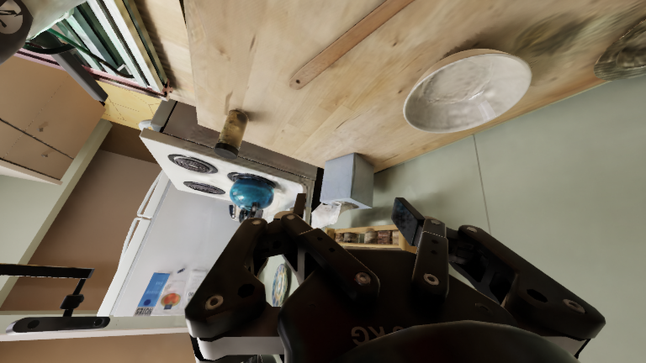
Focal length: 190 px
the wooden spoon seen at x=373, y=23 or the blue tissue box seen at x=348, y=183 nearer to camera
The wooden spoon
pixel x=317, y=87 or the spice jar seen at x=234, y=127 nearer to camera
Pixel x=317, y=87
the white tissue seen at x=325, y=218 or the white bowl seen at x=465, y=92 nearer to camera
The white bowl
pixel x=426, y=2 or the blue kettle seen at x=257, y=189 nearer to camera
Pixel x=426, y=2
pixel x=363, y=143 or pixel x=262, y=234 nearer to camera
Pixel x=262, y=234
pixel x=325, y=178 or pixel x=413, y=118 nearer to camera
Pixel x=413, y=118
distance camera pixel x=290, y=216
113 mm
